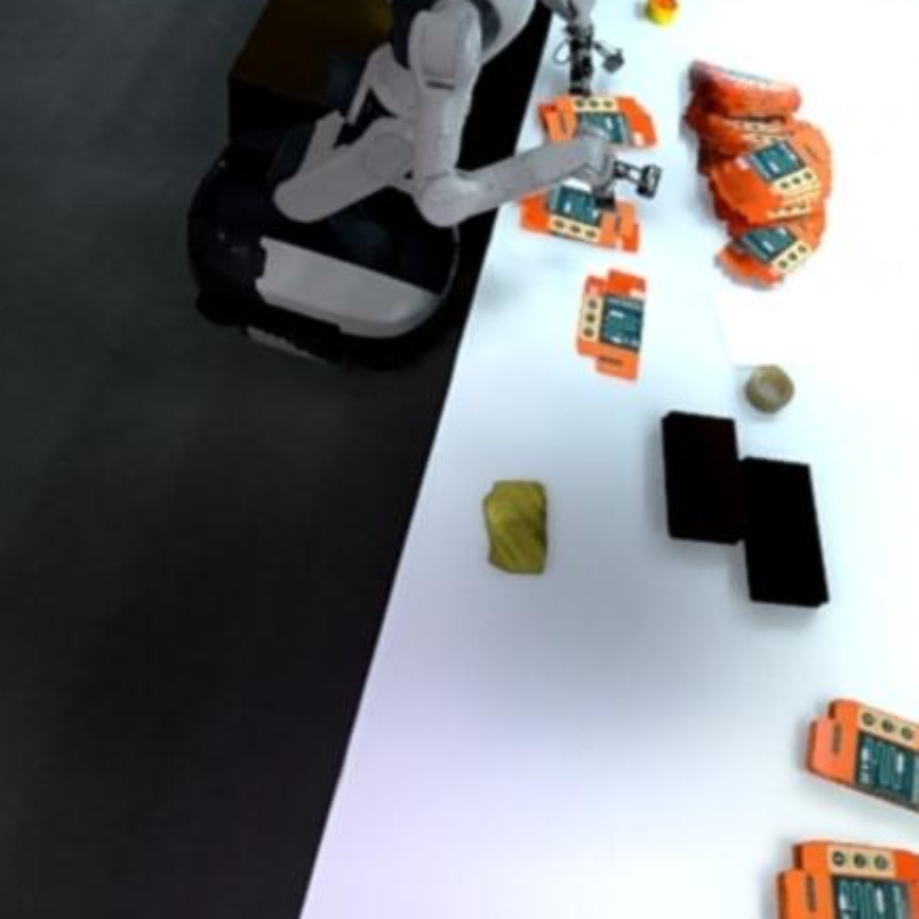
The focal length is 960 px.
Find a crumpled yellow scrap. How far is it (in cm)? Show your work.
Location: (528, 543)
Endpoints: (515, 481), (515, 573)
Span in the image = 573 - 481 = 92 px
Actual span ~ 19.4 cm
Distance from the camera = focal length * actual span / span in the image = 960 * 19.4 / 92 = 202.4 cm
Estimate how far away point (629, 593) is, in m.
1.924
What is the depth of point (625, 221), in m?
2.413
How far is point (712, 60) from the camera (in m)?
2.826
